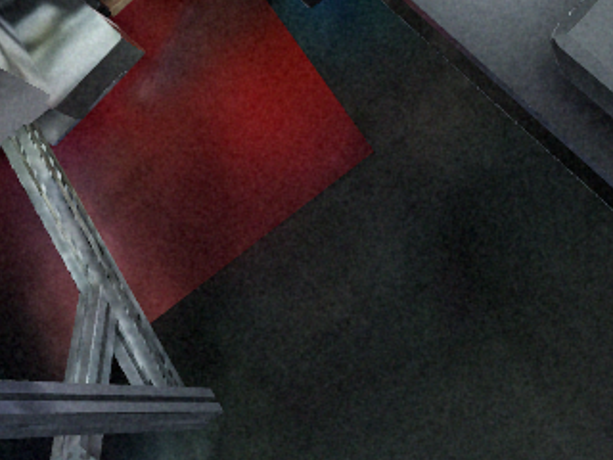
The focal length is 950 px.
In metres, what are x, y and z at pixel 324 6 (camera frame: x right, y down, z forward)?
(0.025, -0.314, 1.327)

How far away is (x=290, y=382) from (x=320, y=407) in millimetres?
52

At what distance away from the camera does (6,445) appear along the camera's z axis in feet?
4.555

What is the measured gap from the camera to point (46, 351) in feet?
4.551

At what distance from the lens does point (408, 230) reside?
4.069ft

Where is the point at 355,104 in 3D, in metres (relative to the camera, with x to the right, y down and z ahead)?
(0.066, -0.171, 1.290)

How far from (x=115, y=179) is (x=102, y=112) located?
0.105 meters

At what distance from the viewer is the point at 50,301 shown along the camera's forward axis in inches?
55.01

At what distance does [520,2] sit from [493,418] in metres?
0.821

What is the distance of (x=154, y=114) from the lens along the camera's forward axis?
4.558 feet

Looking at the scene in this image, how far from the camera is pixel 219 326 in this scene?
1.309 metres

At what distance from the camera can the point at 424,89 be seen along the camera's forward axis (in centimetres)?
126.1

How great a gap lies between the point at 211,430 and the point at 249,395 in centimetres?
6.8

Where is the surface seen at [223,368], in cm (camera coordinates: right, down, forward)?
(-10.8, 18.2, 129.9)

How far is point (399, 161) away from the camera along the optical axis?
125.8 centimetres

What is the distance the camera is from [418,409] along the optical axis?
1204 millimetres

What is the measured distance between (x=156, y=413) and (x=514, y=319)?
44.1 cm
